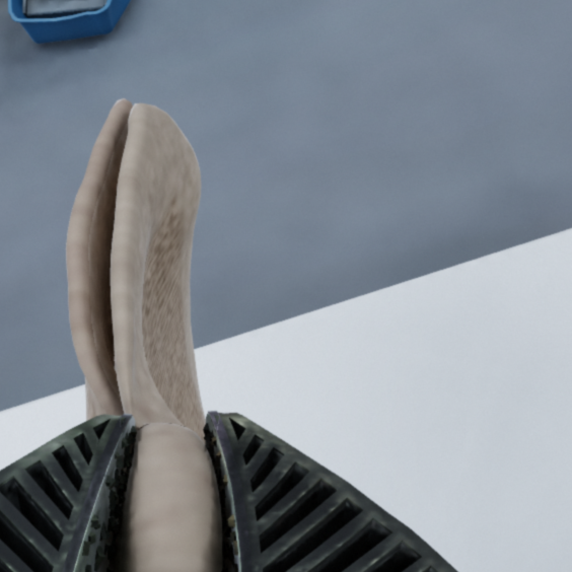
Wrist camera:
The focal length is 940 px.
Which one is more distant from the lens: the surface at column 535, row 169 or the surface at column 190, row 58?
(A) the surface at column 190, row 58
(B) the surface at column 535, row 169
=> A
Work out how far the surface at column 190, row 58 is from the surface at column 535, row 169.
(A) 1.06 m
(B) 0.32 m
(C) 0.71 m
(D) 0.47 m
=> C
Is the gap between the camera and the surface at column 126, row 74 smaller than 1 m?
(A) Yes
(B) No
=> B
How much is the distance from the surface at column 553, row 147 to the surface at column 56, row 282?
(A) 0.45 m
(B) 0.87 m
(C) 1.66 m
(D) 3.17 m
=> B
